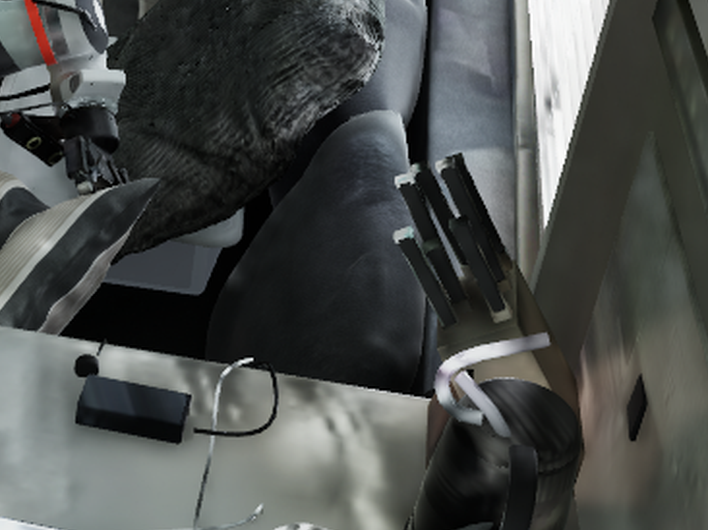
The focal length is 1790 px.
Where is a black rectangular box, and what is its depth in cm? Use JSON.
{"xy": [93, 401], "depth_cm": 177.9}
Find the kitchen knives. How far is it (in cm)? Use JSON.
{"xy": [494, 256], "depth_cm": 174.6}
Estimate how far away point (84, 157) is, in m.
2.387
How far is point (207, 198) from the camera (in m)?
2.636
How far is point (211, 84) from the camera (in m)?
2.643
